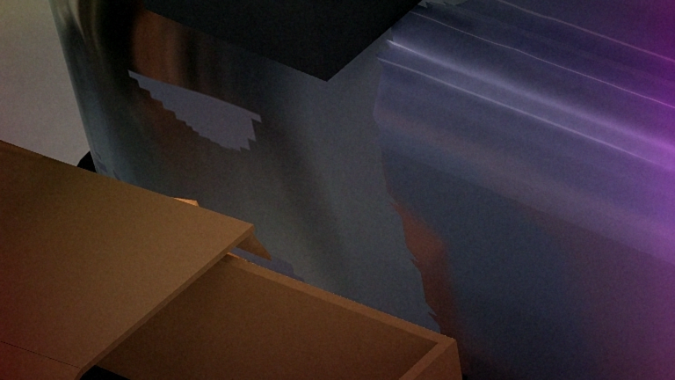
Query: I want to know how far the spot at (315,29) is from the spot at (468,146). Report lengths in metres. Leave out the unit.
Result: 0.11
Query: I want to know how far the spot at (642,76) is from the spot at (615,369). Report lengths in metres. Leave out the unit.
Result: 0.17
Query: I want to know how far the spot at (605,158) is from the spot at (641,33). Report lengths in metres. Leave out the unit.
Result: 0.11
Query: What's the distance to the spot at (315,29) from the camera position, in metres? Leave out the unit.
Result: 1.25
Query: Estimate the distance from the camera to the spot at (642,76). Report lengths in metres. Leave out the unit.
Result: 1.24
Query: How far does the spot at (188,18) lie from the point of view of this shot, in metres? Leave out the unit.
Result: 1.32
Query: Does the gap between the lens and the spot at (605,158) exceed 3 m?
Result: no
Query: In this photo, does the spot at (641,33) lie less than 3 m from the point the shot was taken from?
Result: yes
